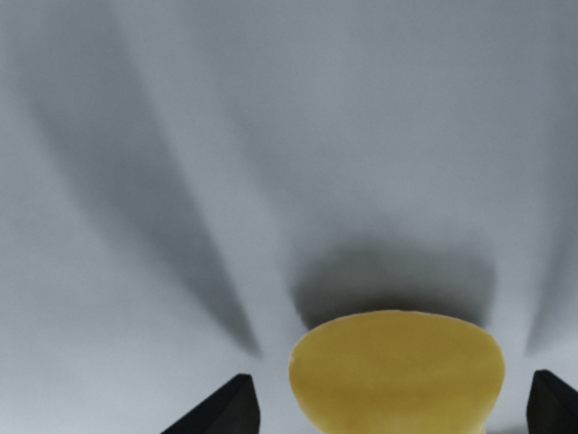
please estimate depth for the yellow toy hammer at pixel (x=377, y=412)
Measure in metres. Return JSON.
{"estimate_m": 0.081}
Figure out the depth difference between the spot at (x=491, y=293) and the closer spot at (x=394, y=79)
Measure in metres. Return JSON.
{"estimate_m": 0.026}
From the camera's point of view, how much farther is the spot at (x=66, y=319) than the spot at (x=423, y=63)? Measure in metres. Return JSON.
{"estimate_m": 0.057}
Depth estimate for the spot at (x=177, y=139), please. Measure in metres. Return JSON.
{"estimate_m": 0.079}
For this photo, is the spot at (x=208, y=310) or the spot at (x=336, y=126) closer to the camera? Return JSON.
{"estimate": "spot at (x=336, y=126)"}
